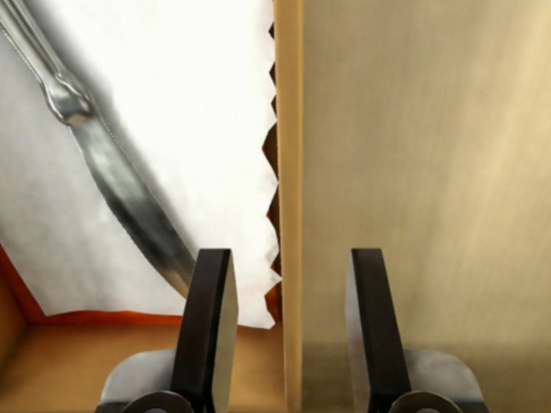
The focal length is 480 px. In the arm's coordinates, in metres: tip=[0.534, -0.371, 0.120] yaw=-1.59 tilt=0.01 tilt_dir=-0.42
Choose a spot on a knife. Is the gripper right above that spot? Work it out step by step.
Knife: pixel (72, 105)
Going straight down, the gripper lands at: (291, 191)
Error right in the picture ~ -0.076 m
Error up in the picture ~ 0.010 m
Picture right, in the arm's axes = (cos(yaw), sin(yaw)) = (cos(-1.59), sin(-1.59)) = (-0.019, -1.000)
Picture up, in the arm's axes = (-sin(yaw), cos(yaw)) = (1.000, -0.019)
Move = error right * picture right + error up * picture up = -0.076 * (-0.019, -1.000) + 0.010 * (1.000, -0.019) = (0.011, 0.076) m
Target = tip + move = (0.534, -0.371) + (0.011, 0.076) = (0.545, -0.295) m
Distance to move = sqrt(0.011**2 + 0.076**2) = 0.077 m
Lined up (within 0.02 m)? 0.077 >= 0.02, so no
